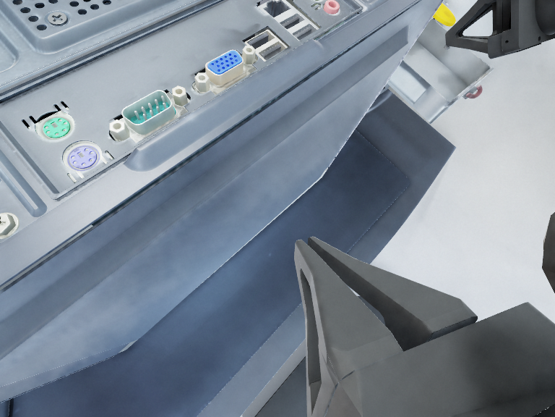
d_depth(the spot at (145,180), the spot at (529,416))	0.029 m
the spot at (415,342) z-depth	0.085 m
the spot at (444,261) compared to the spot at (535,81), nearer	The spot at (535,81)
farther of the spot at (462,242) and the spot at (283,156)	The spot at (462,242)
